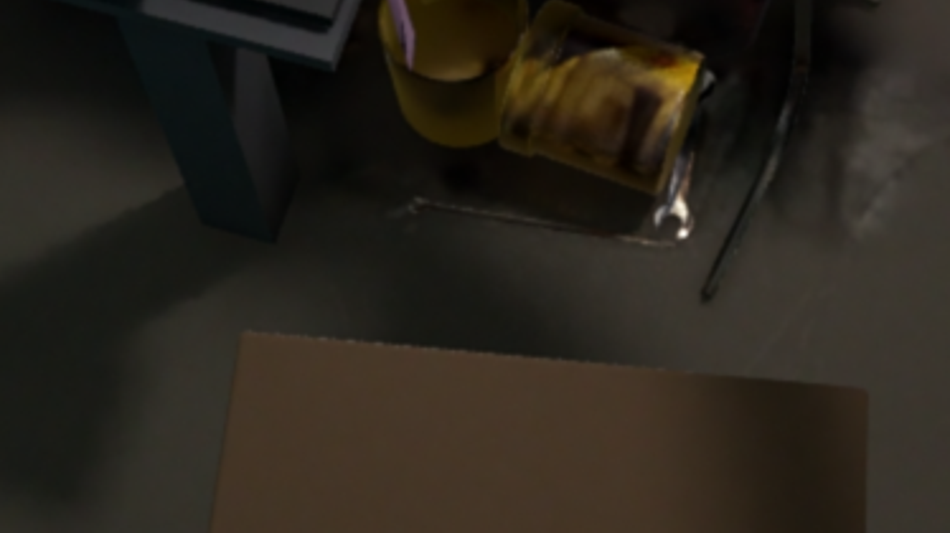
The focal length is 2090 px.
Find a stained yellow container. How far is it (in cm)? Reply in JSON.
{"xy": [641, 115], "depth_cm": 130.2}
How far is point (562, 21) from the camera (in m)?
1.330
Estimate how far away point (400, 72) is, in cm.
133.1
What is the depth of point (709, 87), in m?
1.406
